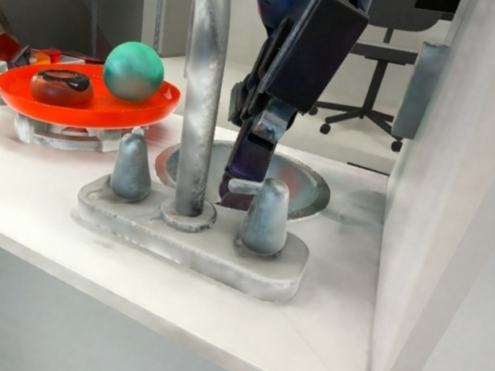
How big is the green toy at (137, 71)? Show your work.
True span: about 6.4 cm
Opposite edges: (102, 71), (163, 71)
Span in pixels = 163 - 102 = 61 px
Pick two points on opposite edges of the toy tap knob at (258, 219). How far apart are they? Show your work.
True span: about 4.2 cm
Opposite edges: (258, 182), (258, 254)
Span in pixels = 254 - 182 = 72 px
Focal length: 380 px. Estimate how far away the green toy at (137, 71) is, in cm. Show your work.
Depth = focal length * true span / span in pixels = 380 * 6.4 / 61 = 39.9 cm
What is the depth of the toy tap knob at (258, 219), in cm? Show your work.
Depth = focal length * true span / span in pixels = 380 * 4.2 / 72 = 22.2 cm
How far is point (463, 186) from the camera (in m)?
0.131
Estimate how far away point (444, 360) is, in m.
0.131
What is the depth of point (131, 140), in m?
0.239
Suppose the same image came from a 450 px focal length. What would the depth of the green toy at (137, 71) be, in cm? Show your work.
Depth = focal length * true span / span in pixels = 450 * 6.4 / 61 = 47.2 cm
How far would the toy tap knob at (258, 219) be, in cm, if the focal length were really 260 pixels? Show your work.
Depth = focal length * true span / span in pixels = 260 * 4.2 / 72 = 15.2 cm
